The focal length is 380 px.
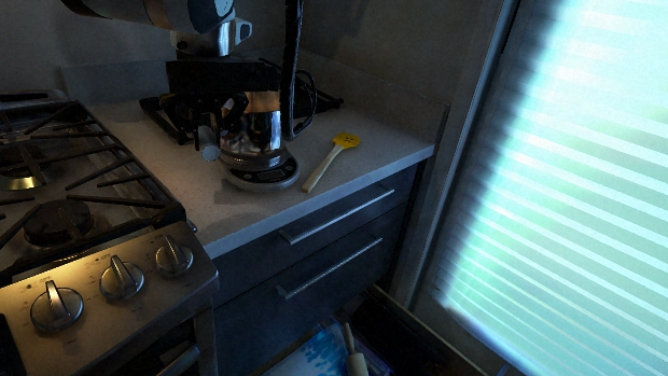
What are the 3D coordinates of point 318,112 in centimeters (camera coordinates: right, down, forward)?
(-4.5, -22.1, 110.5)

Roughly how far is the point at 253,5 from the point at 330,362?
43.59 inches

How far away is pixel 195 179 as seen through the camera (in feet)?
2.464

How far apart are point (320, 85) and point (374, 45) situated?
0.851 feet

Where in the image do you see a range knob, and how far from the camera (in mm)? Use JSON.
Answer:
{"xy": [179, 254], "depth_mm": 515}

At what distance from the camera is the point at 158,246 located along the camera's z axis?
1.808ft

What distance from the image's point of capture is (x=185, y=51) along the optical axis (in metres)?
0.517

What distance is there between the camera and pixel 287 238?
742 mm

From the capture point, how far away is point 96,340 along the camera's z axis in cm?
45.1

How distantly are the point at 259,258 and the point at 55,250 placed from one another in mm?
347

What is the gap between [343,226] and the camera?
946 millimetres

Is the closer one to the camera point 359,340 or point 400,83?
point 400,83

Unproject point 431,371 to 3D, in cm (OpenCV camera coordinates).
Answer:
(32.7, 61.3, 126.2)

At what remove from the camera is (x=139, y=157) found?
31.20 inches

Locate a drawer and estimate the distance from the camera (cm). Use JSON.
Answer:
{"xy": [304, 291], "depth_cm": 95.8}

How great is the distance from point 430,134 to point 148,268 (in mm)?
785

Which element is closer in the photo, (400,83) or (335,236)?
(335,236)

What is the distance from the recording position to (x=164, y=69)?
105.5 cm
